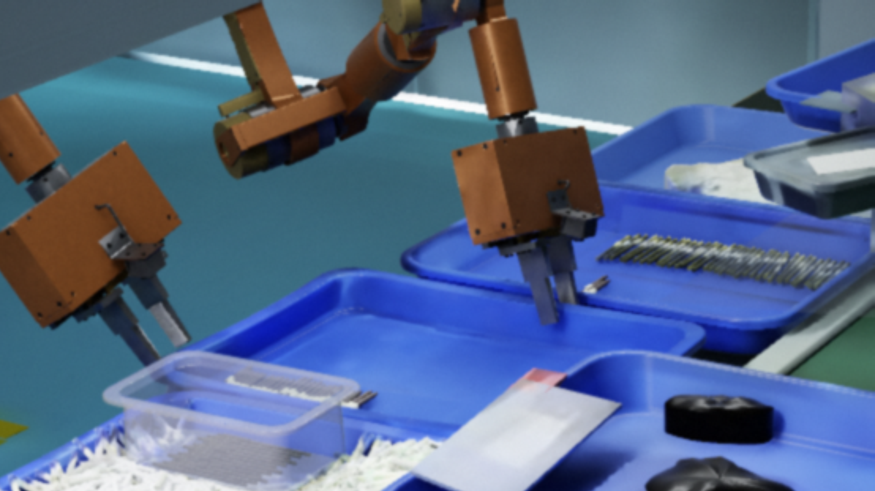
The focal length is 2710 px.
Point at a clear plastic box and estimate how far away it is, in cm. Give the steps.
Position in the image: (272, 466)
Edge pixels: (102, 398), (344, 444)
Span in the image = √((344 - 102)² + (444 - 398)²) = 246 px
Actual span ≈ 19.0 cm
Distance = focal length · actual span / span in the image = 2710 · 19.0 / 246 = 209.3 cm
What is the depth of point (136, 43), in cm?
53.9
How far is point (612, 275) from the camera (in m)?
2.54
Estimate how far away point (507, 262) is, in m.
2.59
